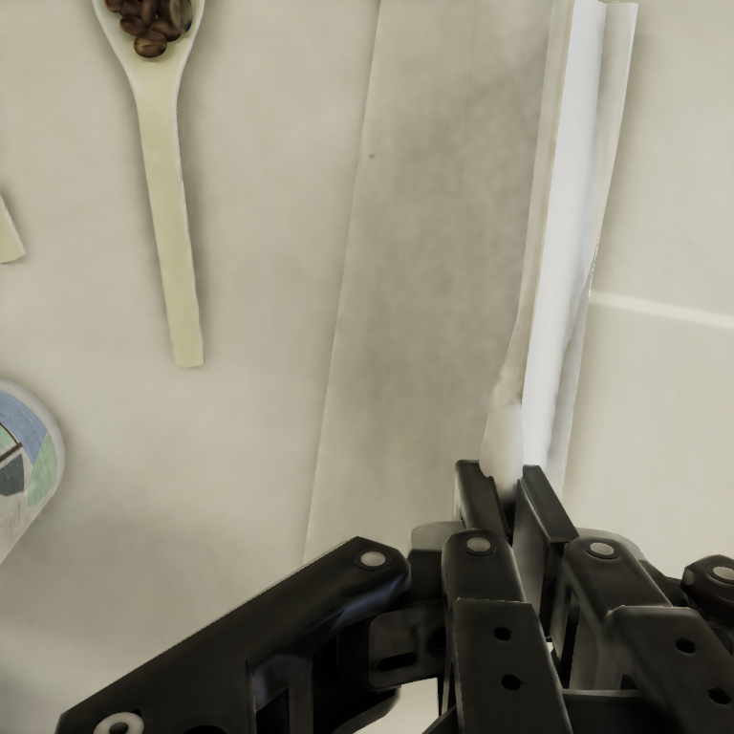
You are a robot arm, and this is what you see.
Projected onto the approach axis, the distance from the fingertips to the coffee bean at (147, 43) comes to 3.4 inches.
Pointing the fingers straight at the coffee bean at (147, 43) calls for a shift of 3.9 inches to the left and 4.4 inches up.
